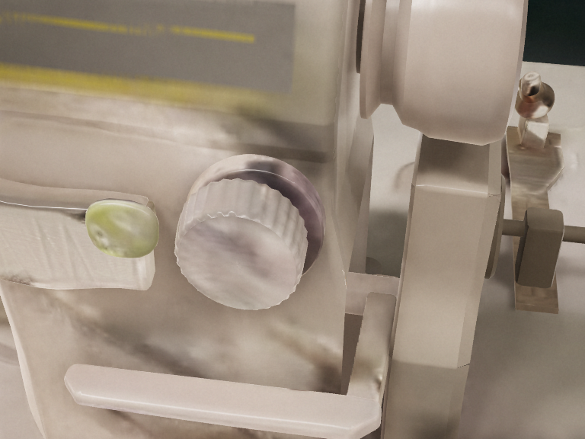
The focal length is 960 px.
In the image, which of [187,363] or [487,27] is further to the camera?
[187,363]

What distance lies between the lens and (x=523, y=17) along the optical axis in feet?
0.94

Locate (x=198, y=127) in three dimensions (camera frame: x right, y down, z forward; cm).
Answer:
(-2.9, -2.8, 29.8)

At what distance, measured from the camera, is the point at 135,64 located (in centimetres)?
29.2

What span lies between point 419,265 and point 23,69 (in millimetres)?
152

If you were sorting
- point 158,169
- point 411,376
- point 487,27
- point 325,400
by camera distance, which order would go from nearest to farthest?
point 487,27 → point 158,169 → point 325,400 → point 411,376

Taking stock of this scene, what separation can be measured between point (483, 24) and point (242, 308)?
0.12 metres

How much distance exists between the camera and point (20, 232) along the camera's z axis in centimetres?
32.1

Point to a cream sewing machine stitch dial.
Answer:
[254, 268]

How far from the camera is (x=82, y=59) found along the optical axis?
0.965 feet

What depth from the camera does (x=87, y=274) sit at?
0.33m

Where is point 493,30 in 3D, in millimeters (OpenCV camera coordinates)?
(59, -56, 283)

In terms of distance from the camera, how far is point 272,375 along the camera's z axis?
357 mm

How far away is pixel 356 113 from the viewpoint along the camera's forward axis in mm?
356

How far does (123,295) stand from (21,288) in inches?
1.50

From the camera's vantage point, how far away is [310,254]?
31.6 centimetres

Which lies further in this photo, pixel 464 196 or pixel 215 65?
pixel 464 196

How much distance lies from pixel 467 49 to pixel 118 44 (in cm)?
10.4
